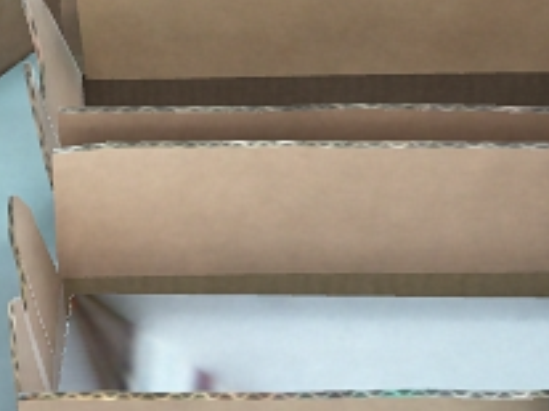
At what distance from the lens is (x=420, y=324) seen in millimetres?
776

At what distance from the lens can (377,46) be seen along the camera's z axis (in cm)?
88.2

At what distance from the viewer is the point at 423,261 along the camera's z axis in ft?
2.605

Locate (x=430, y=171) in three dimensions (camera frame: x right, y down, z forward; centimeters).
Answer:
(5.1, -1.1, 76.8)

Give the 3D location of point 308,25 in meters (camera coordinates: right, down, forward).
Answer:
(0.013, -0.067, 0.876)

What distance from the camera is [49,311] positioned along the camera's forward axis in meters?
0.772

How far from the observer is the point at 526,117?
0.779m

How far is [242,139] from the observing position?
2.573 feet

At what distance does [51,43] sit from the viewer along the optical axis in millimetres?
866

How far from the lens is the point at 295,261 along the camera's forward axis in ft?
2.605

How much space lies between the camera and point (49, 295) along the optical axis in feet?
2.549
